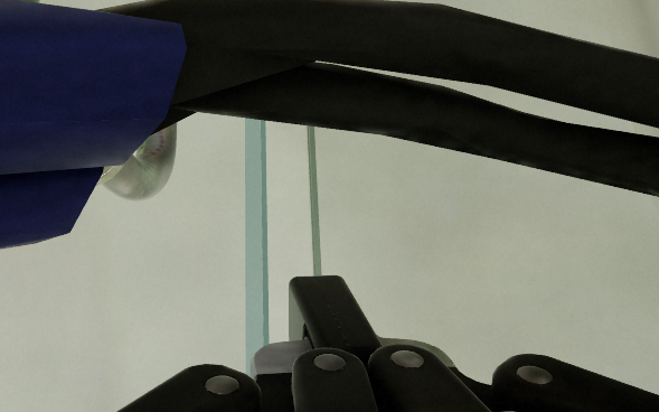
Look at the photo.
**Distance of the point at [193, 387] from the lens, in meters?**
0.115m

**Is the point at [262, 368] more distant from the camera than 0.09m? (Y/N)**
Y

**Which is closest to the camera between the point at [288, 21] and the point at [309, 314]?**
The point at [288, 21]

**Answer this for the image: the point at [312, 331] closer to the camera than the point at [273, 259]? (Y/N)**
Y

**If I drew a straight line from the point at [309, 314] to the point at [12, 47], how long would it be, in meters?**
0.123m

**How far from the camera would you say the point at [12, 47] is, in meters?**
0.030m

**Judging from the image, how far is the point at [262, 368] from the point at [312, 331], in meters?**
0.014m

